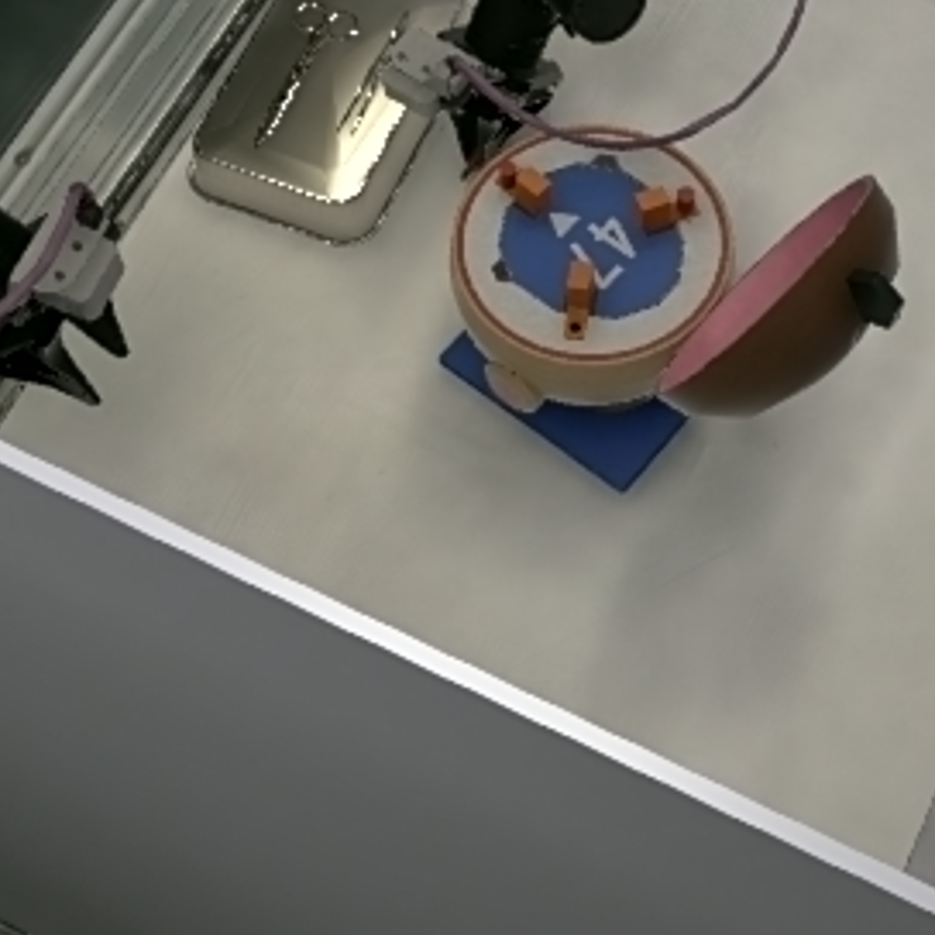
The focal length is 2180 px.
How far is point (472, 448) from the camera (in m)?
1.537
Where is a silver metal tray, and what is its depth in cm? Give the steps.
Location: (228, 170)
Edge pixels: (246, 48), (425, 138)
Apparent span = √((425 − 246)² + (138 − 48)²) = 200 px
Actual span ≈ 15.1 cm
Depth = focal length × actual span ÷ apparent span = 2180 × 15.1 ÷ 200 = 164.6 cm
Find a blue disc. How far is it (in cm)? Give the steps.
Location: (575, 218)
Edge pixels: (502, 228), (681, 254)
Apparent span = √((681 − 502)² + (254 − 228)²) = 181 px
Actual span ≈ 12.0 cm
Depth = focal length × actual span ÷ apparent span = 2180 × 12.0 ÷ 181 = 144.5 cm
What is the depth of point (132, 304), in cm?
160.3
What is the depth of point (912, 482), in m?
1.514
